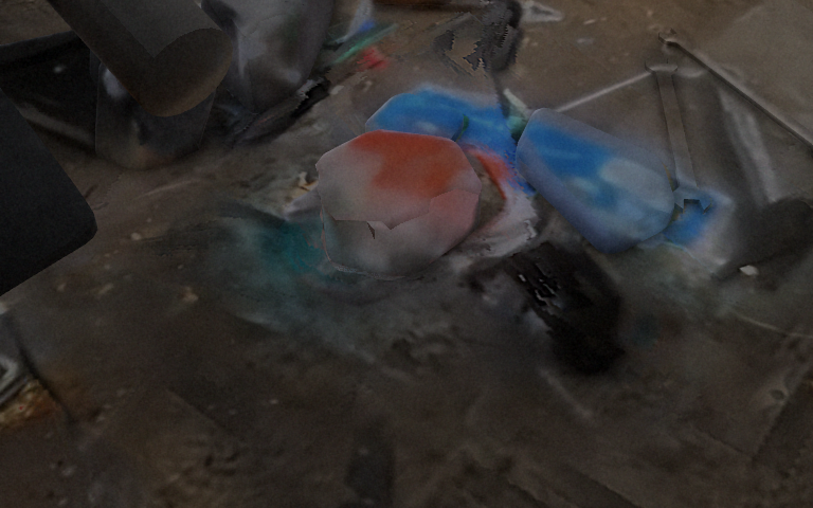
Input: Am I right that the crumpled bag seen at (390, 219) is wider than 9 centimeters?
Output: Yes.
